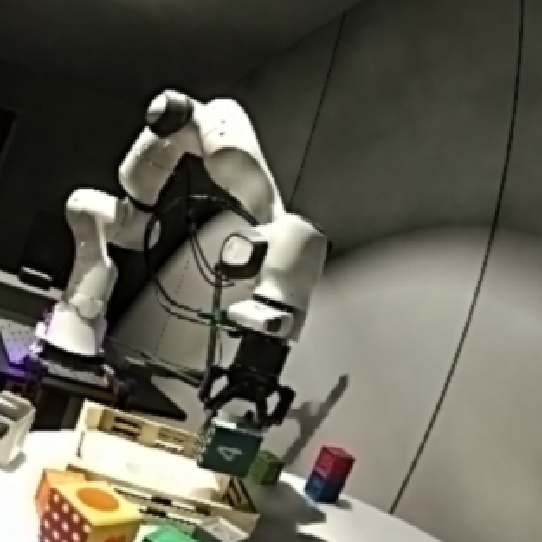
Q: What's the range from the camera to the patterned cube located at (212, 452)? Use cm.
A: Around 69.4 cm.
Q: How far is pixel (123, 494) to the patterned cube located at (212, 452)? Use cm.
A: About 14.5 cm.
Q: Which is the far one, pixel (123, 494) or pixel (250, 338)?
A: The farther one is pixel (250, 338).
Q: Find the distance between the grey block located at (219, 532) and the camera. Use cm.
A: About 57.2 cm from the camera.
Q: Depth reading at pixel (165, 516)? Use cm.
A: The camera is 62.7 cm from pixel (165, 516).
